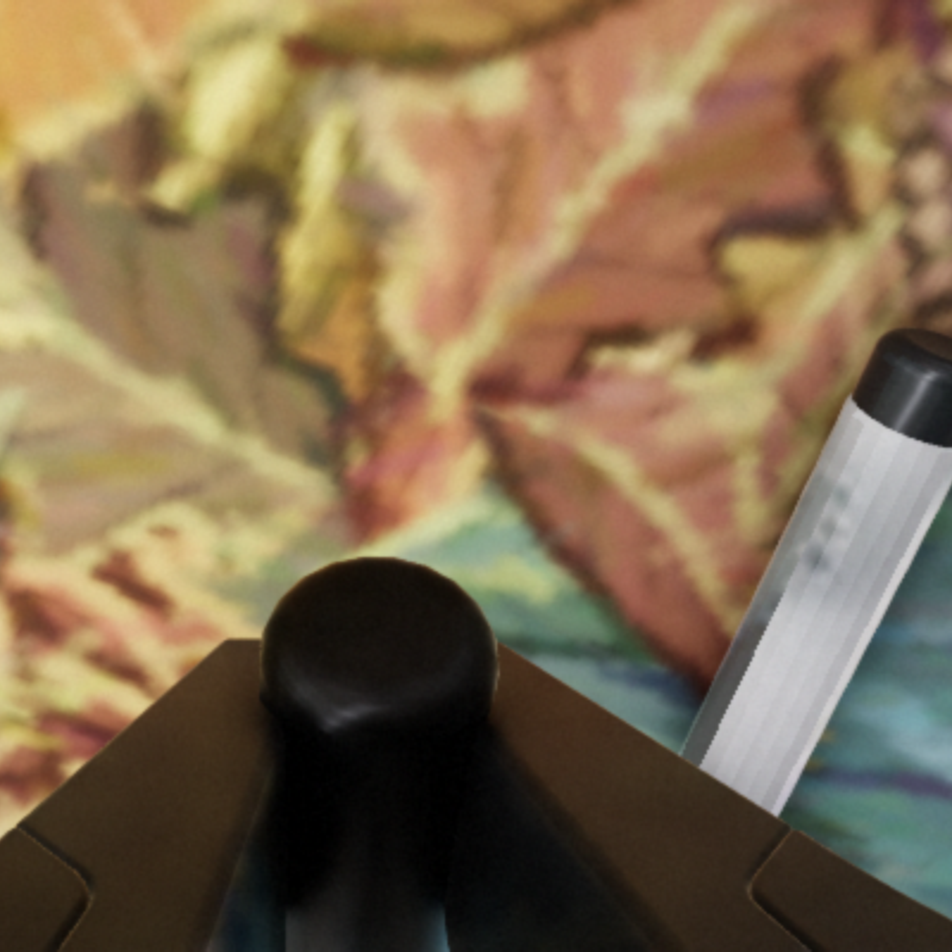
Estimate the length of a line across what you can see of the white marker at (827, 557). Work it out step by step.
True size ≈ 1.4 cm
Edges: (783, 534), (894, 592)
Size in pixels = √((894 − 783)² + (592 − 534)²) = 125 px
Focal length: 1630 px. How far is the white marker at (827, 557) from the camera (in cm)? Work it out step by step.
Depth = focal length × true size ÷ size in pixels = 1630 × 1.4 ÷ 125 = 18.3 cm
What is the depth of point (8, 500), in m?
0.19
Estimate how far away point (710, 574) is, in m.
0.20
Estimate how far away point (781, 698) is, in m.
0.20
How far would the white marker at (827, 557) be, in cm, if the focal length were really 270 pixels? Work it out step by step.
Depth = focal length × true size ÷ size in pixels = 270 × 1.4 ÷ 125 = 3.0 cm
